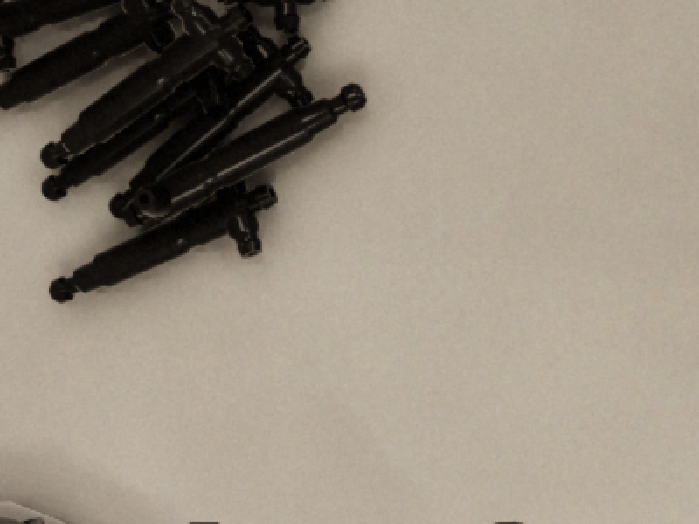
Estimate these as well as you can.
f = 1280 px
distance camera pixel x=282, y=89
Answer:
Approx. 269 mm
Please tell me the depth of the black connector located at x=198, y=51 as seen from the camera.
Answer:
Approx. 261 mm
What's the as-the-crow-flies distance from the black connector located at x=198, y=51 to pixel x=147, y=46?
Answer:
Approx. 22 mm
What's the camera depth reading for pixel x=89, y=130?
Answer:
Approx. 273 mm
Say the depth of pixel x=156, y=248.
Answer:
Approx. 279 mm
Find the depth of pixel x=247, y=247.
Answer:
Approx. 273 mm
